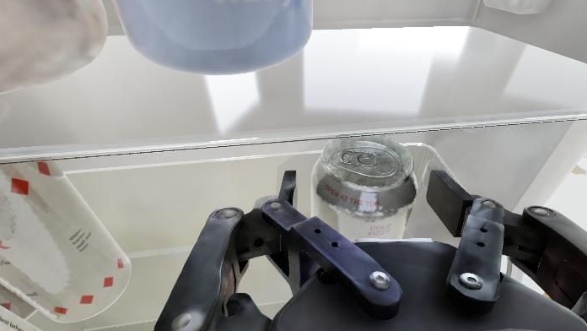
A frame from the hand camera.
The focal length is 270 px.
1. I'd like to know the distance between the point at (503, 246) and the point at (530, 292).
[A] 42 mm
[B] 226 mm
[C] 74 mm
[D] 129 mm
[A]
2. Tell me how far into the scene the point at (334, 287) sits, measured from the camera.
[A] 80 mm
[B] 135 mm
[A]
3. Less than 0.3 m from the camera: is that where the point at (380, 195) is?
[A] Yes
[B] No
[A]
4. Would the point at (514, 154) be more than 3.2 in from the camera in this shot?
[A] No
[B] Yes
[B]
